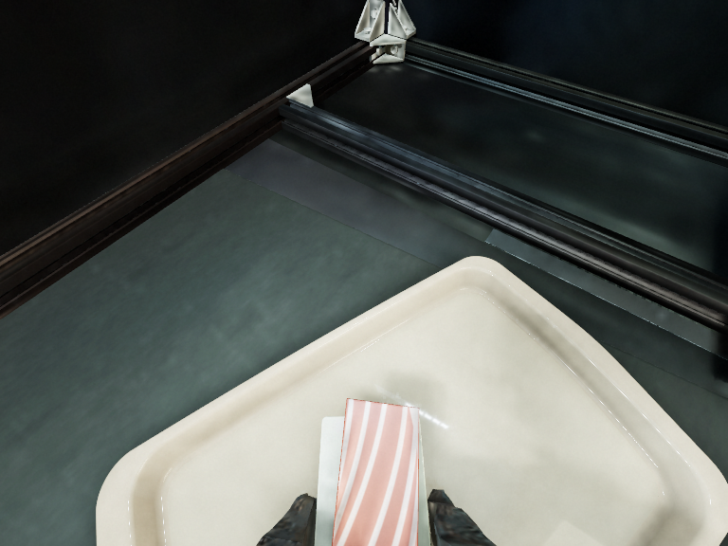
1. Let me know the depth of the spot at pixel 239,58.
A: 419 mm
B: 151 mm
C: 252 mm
C: 252 mm
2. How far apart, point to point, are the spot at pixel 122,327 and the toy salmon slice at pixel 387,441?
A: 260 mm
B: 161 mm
B: 161 mm
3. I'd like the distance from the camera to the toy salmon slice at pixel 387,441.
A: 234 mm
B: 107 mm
B: 107 mm
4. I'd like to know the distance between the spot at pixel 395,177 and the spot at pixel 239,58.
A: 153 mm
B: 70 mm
A: 153 mm
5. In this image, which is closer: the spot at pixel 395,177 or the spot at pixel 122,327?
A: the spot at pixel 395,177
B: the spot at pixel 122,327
B: the spot at pixel 122,327
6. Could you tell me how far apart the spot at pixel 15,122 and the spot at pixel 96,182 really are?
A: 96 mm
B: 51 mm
B: 51 mm
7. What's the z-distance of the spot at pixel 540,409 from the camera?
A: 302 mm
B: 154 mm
B: 154 mm
